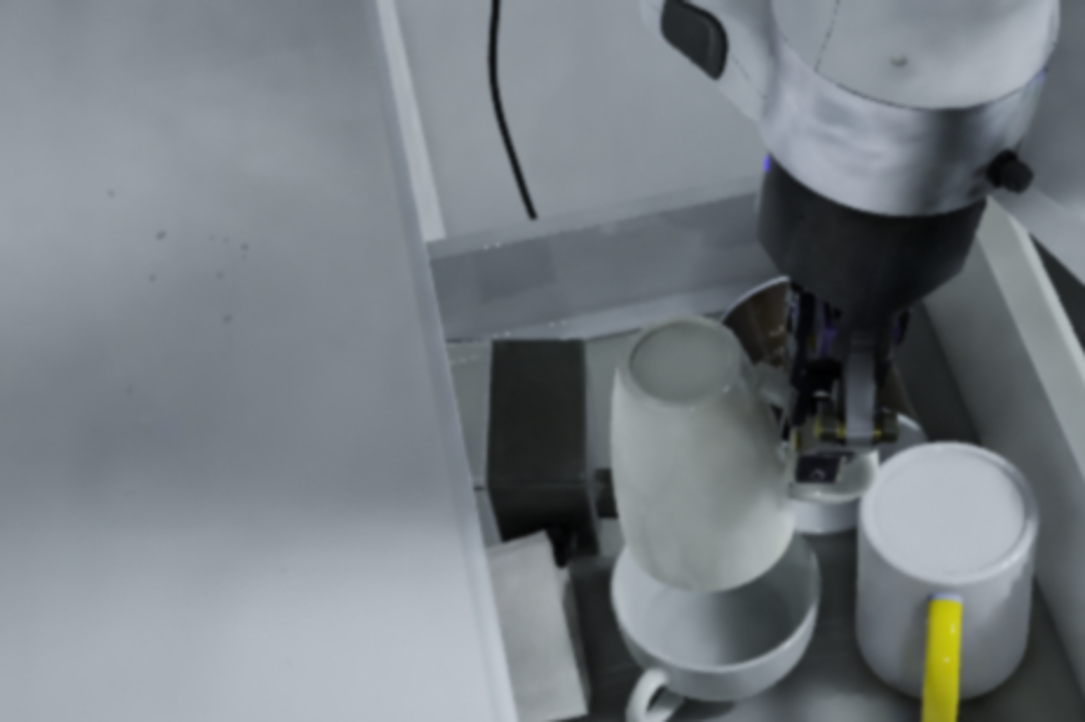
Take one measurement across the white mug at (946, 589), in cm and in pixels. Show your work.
Actual span ≈ 7.8 cm
Edges: (858, 587), (1030, 591)
Span in the image = √((1030 - 858)² + (591 - 587)²) = 172 px
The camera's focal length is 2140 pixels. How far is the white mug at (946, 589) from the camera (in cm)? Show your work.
Distance from the camera = focal length × actual span / span in the image = 2140 × 7.8 / 172 = 97.0 cm
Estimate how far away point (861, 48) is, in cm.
62.2
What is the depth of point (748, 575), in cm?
84.4
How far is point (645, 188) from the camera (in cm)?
201.1
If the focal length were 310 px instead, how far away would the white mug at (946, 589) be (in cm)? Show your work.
Distance from the camera = focal length × actual span / span in the image = 310 × 7.8 / 172 = 14.1 cm
